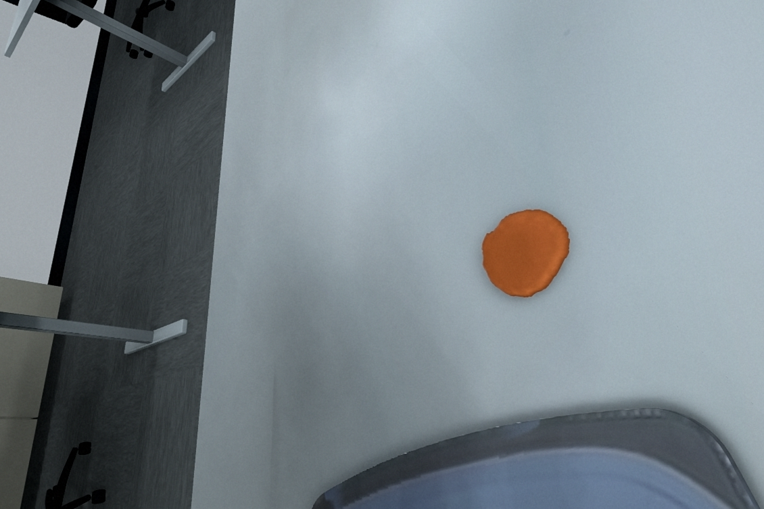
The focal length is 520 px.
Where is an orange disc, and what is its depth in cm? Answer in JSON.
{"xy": [518, 272], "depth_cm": 25.5}
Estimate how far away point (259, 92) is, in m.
0.510
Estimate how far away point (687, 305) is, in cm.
20.4
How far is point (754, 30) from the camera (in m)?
0.211
